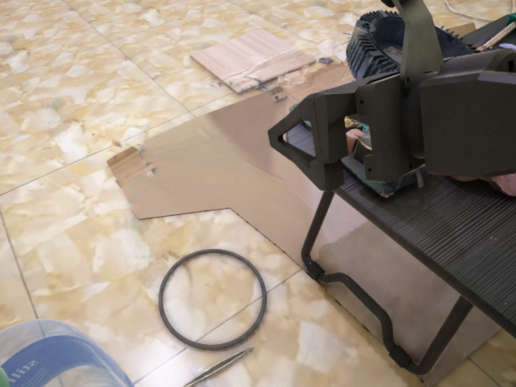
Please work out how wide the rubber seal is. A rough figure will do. Approx. 18 centimeters
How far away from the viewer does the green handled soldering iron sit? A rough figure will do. Approx. 61 centimeters
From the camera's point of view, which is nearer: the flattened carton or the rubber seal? The rubber seal
